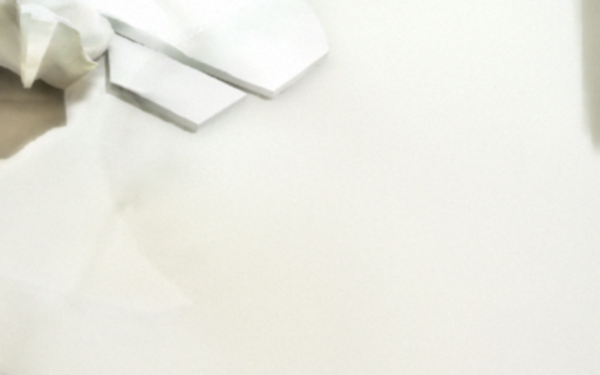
**Question:** is the camera less than 9.5 inches away from the flat white paper at 177,89
Format: JSON
**Answer:** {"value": false}

**Question:** please estimate depth for the spot at 268,54
Use inches. No need to be exact. Format: JSON
**Answer:** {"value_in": 21}

**Question:** How far is the spot at 131,84 from me, looking through this camera (inches)? No need to be exact. Format: JSON
**Answer:** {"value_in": 19}

**Question:** I need the actual distance from the spot at 54,36 to the flat white paper at 177,89, not the on-screen one. Use inches. No need to be exact. Format: JSON
**Answer:** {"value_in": 3}

**Question:** From where this photo was taken, how far away is the spot at 116,81 (inches)? No need to be exact. Format: JSON
**Answer:** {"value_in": 19}

**Question:** What's the 3D distance the spot at 239,14 to the spot at 131,84 (inches)? No need to be exact. Format: JSON
**Answer:** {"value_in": 3}

**Question:** Which of the spot at 91,66 and the spot at 239,14 is at the greater distance from the camera? Format: JSON
**Answer:** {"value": "spot at 239,14"}

**Question:** Give the depth of the spot at 205,90 relative to the camera. Use inches. No need to be exact. Format: JSON
**Answer:** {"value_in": 20}

